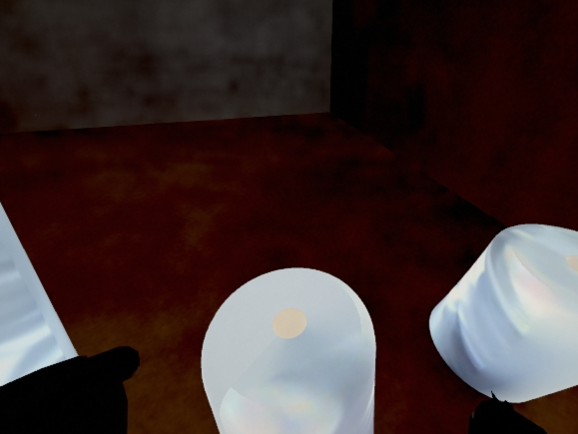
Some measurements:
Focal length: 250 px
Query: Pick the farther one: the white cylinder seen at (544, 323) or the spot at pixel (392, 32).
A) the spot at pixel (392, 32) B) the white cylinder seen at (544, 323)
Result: A) the spot at pixel (392, 32)
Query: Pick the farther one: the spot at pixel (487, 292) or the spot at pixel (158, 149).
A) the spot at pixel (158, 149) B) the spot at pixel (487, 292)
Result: A) the spot at pixel (158, 149)
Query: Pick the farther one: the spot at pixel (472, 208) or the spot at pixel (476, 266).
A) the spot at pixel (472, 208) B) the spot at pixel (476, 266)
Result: A) the spot at pixel (472, 208)
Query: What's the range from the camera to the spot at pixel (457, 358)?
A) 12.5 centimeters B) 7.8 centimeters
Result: A) 12.5 centimeters
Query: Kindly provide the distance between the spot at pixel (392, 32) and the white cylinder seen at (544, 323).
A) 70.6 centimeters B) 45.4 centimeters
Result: B) 45.4 centimeters
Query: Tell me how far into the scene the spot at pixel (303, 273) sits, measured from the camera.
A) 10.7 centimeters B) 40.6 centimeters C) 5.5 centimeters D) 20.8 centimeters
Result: A) 10.7 centimeters
